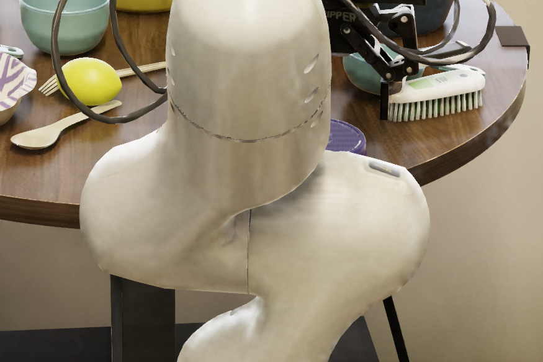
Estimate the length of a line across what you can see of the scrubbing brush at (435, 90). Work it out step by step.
True span ≈ 3.9 cm
Edge pixels: (433, 74), (438, 113)
Span in the image = √((438 − 433)² + (113 − 74)²) = 39 px
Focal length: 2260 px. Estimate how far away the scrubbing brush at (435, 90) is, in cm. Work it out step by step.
Distance from the camera = focal length × true span ÷ span in the image = 2260 × 3.9 ÷ 39 = 226.0 cm
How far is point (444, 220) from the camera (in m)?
3.227
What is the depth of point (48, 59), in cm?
225.3
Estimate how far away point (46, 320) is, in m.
3.286
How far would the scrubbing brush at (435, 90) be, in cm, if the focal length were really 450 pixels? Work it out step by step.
Distance from the camera = focal length × true span ÷ span in the image = 450 × 3.9 ÷ 39 = 45.0 cm
